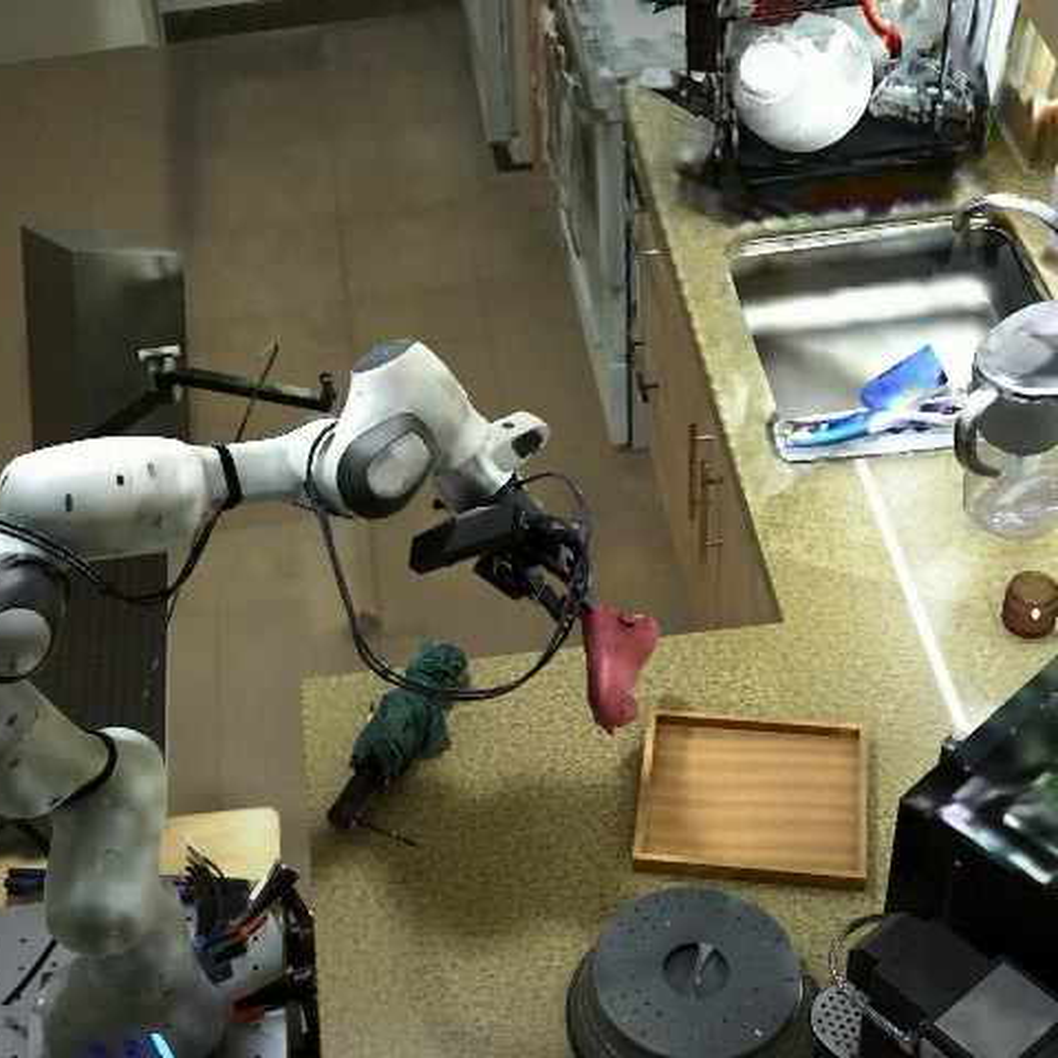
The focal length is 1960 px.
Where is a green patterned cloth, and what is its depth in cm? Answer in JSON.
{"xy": [386, 737], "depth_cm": 229.1}
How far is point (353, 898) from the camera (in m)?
2.19
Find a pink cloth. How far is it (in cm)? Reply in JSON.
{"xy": [609, 704], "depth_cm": 213.9}
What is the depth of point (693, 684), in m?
2.37
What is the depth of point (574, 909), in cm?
214.7
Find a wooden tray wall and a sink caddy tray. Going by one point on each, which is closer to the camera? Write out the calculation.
Wooden tray wall: at (840, 878), depth: about 211.2 cm
Sink caddy tray: at (876, 446), depth: about 263.8 cm
Depths: 211.2 < 263.8
Closer: wooden tray wall
